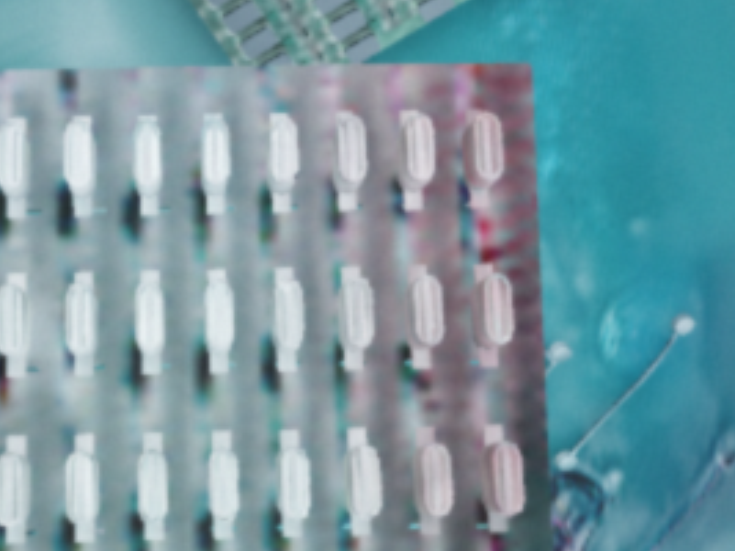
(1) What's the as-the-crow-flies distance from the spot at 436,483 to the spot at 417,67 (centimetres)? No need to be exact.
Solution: 5 cm
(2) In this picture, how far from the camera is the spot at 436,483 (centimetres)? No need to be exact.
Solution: 13 cm
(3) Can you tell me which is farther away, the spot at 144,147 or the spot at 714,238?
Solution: the spot at 714,238
